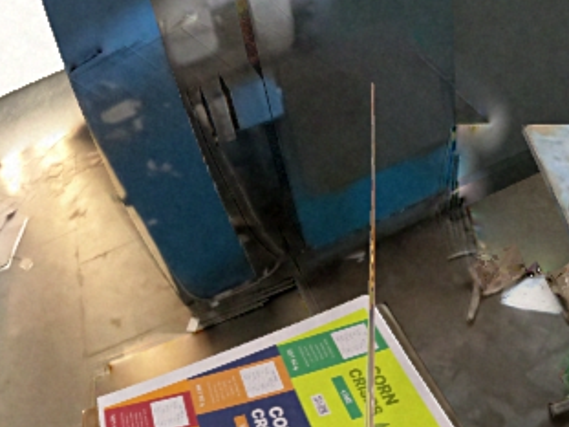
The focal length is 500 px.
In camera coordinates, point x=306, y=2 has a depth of four feet.
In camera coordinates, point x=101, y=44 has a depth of four feet.
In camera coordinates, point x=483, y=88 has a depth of six feet.
